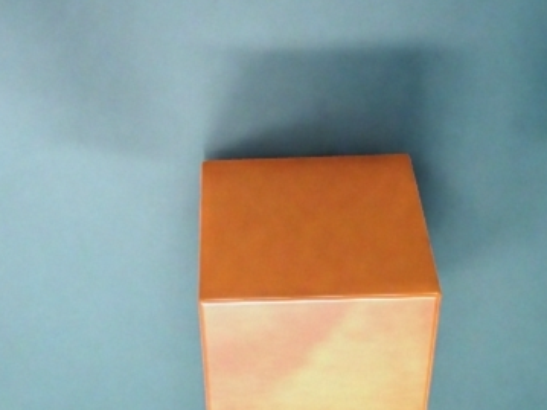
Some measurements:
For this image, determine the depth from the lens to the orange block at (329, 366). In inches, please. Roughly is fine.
Depth: 4 inches.

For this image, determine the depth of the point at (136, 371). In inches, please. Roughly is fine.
Depth: 6 inches.

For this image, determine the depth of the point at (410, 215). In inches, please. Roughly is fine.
Depth: 4 inches.

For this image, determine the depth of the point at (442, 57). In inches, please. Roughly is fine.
Depth: 4 inches.

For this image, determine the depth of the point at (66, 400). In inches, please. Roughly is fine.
Depth: 6 inches.

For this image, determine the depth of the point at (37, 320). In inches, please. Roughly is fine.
Depth: 5 inches.

